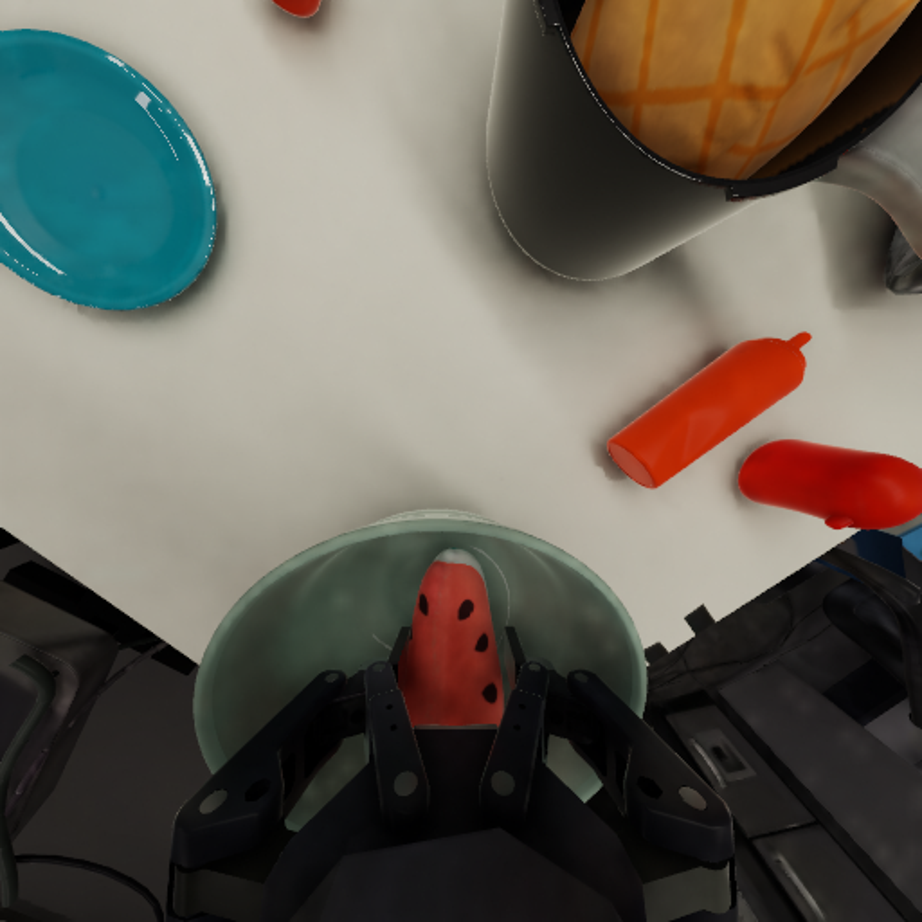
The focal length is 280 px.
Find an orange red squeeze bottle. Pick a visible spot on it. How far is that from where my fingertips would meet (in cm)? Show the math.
Where the fingertips would meet: pixel (457, 641), depth ≈ 17.3 cm
Orange red squeeze bottle: pixel (670, 434), depth ≈ 14.4 cm
Forward = object depth - fingertip depth = 14.4 - 17.3 = -2.9 cm
Right of the fingertips ≈ 10.9 cm
Down from the fingertips ≈ -12.2 cm
Distance = sqrt(forward^2 + right^2 + down^2) = sqrt((-2.9)^2 + 10.9^2 + (-12.2)^2) = 16.6 cm
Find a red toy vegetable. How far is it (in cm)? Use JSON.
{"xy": [872, 483], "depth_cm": 13.4}
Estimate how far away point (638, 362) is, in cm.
16.7
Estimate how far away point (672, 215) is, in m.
0.087
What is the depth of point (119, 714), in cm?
112.4
